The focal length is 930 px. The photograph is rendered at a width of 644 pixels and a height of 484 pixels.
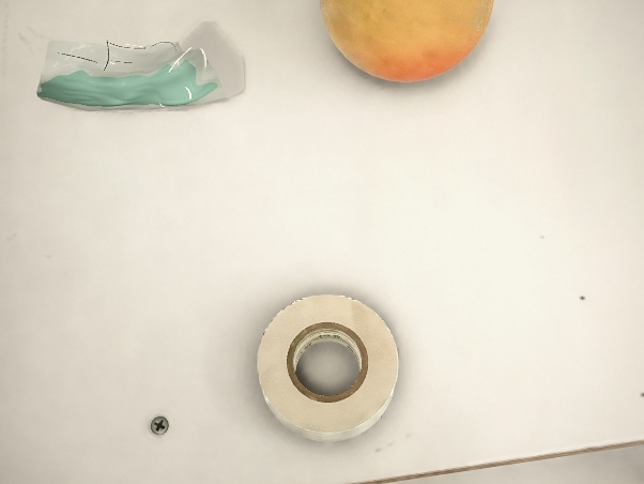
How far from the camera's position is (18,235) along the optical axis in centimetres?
39.7

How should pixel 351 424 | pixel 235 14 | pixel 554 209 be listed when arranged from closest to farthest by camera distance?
pixel 351 424 → pixel 554 209 → pixel 235 14

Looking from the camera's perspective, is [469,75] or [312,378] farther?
[469,75]

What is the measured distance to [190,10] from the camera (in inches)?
17.22

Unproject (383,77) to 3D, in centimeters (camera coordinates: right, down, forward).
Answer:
(2.7, -7.1, 40.3)

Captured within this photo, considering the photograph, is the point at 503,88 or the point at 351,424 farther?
the point at 503,88

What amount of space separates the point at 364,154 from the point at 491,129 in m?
0.06

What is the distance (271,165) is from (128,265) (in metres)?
0.07

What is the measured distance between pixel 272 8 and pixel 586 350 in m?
0.21

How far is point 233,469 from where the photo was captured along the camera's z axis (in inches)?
14.21

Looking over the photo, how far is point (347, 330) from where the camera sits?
14.15 inches

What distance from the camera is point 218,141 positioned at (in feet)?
1.35

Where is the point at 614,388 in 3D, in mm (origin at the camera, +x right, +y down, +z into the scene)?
(116, 58, 371)

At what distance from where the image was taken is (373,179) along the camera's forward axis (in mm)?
405

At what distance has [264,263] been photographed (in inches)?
15.41

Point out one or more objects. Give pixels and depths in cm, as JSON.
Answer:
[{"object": "masking tape roll", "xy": [334, 321], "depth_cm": 36.1}]

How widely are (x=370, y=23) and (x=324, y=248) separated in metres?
0.10

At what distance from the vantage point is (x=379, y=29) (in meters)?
0.38
